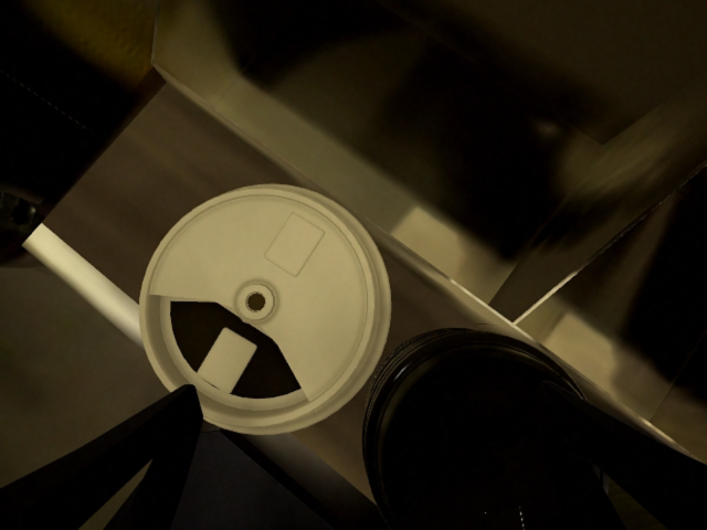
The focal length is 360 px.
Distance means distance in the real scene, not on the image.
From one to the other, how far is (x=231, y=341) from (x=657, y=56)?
0.690 ft

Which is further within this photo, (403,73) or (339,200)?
(403,73)

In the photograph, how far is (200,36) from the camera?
185mm

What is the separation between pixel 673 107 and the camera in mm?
154

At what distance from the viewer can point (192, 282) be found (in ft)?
0.41

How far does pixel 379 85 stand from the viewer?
223 mm

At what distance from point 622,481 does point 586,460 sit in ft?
0.07

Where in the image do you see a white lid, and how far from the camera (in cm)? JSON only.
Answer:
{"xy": [334, 268], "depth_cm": 12.5}

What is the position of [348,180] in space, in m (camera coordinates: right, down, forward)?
(-0.003, -0.050, 0.215)

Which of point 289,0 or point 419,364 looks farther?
point 289,0

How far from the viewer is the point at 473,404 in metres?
0.14

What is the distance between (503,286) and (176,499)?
0.17 m

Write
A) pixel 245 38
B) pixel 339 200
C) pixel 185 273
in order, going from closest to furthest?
pixel 185 273
pixel 339 200
pixel 245 38

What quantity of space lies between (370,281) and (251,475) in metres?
0.74

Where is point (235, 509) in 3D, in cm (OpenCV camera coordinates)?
(-22.7, 47.2, 70.3)

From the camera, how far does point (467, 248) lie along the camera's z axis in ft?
0.68

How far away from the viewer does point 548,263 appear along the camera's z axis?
0.530 ft

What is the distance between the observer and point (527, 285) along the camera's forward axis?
166 millimetres
